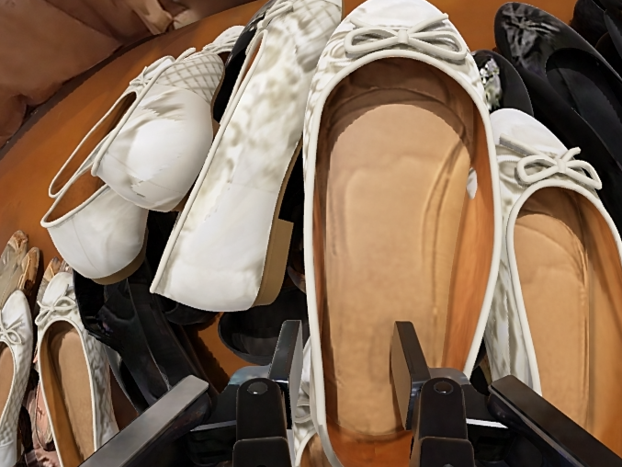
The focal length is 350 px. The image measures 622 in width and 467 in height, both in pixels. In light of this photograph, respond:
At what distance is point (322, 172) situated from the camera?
16.8cm

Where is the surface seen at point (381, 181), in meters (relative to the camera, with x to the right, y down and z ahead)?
(0.034, -0.026, 0.166)

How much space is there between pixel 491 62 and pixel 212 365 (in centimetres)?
35.7

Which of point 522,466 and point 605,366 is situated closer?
point 522,466

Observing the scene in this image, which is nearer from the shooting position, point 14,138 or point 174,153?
point 174,153

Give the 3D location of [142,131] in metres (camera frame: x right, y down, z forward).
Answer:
(-0.084, -0.052, 0.156)

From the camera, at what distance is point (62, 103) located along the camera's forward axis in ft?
1.741

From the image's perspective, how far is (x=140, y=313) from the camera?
0.749 ft

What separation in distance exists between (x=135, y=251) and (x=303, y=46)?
0.577 feet

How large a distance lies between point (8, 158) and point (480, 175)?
0.890m

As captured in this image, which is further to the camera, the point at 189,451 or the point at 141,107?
the point at 141,107

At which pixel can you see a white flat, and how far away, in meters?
[168,131], 0.161 meters

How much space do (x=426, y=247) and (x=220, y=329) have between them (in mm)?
165

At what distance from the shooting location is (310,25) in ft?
0.575

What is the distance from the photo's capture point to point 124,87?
0.461m

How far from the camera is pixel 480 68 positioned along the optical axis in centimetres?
22.4

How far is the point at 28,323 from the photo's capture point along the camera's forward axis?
13.63 inches

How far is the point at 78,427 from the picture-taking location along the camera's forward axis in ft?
0.872
